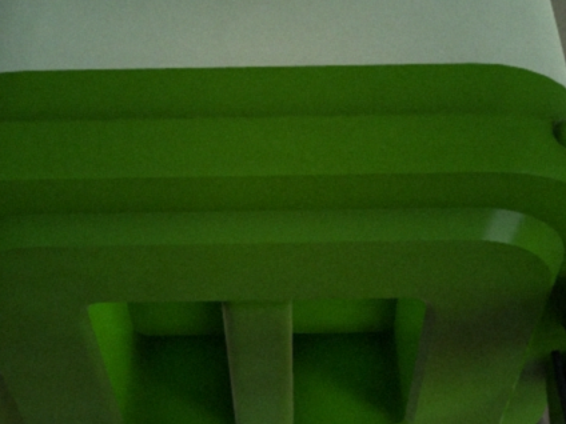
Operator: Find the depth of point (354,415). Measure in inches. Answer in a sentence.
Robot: From where the picture was taken, point (354,415) is about 5.8 in away.
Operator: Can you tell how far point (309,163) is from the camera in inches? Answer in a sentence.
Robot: Looking through the camera, point (309,163) is about 4.1 in away.
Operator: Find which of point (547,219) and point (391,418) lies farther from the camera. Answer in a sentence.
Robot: Between point (547,219) and point (391,418), the greater distance from the camera belongs to point (391,418).
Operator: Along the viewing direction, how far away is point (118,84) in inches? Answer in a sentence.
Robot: The distance from the camera to point (118,84) is 4.3 in.
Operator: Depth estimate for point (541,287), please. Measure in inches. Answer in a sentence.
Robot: Along the camera's viewing axis, point (541,287) is 4.5 in out.
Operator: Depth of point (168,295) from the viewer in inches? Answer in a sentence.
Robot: The depth of point (168,295) is 4.5 in.
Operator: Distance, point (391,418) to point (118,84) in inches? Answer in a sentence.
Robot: Measured in 3D, the distance from point (391,418) to point (118,84) is 2.3 in.
